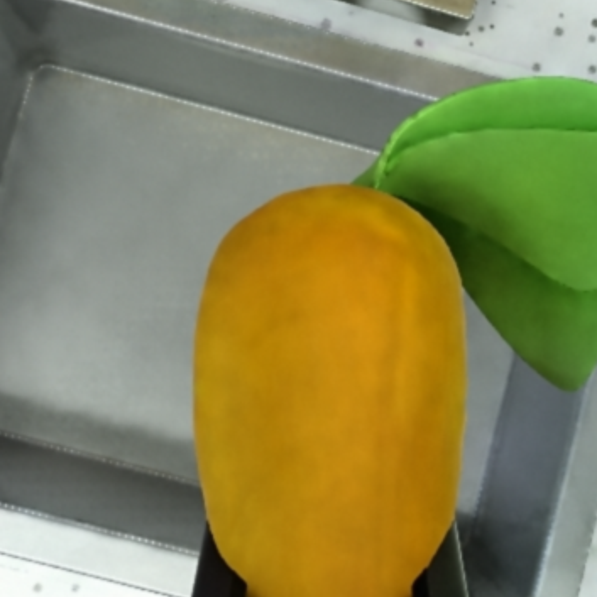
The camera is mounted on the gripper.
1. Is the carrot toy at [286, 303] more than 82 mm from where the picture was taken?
Yes
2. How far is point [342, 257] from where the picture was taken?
The camera sees point [342, 257] at a depth of 143 mm.
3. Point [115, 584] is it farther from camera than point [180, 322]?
No
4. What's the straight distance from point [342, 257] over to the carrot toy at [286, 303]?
The actual distance between point [342, 257] and the carrot toy at [286, 303] is close to 9 mm.
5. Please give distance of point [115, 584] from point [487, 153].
The distance from point [115, 584] to point [487, 153] is 241 mm.
